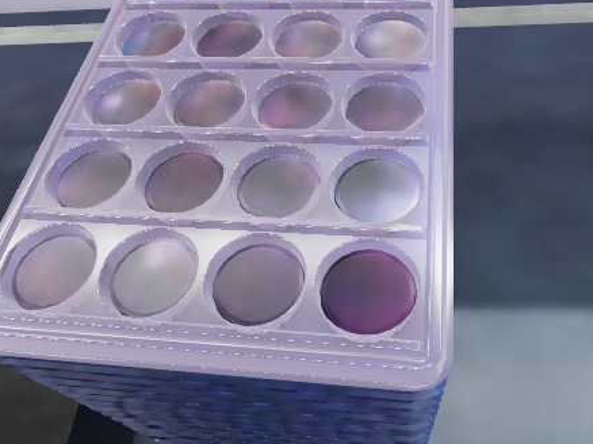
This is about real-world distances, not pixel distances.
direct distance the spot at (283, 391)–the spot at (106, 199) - 19.5 cm
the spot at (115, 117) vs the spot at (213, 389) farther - the spot at (115, 117)
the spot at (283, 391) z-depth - 36.7 cm
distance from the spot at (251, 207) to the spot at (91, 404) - 24.4 cm
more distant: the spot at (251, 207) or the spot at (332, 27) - the spot at (332, 27)
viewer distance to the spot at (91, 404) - 48.3 cm
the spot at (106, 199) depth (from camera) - 41.4 cm
